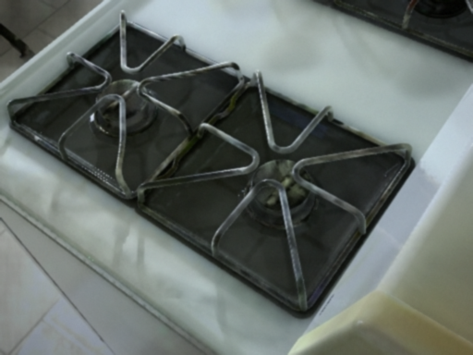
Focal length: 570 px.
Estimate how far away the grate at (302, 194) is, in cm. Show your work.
Physical size ~ 21.7 cm
Endpoints: (199, 126), (363, 234)
Size in the image = sqrt((363 - 199)**2 + (234 - 126)**2) = 196 px
Distance from the camera = focal length * physical size / size in the image = 570 * 21.7 / 196 = 63.1 cm
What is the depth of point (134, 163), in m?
0.683
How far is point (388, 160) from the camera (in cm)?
63.4
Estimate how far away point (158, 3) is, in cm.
82.0
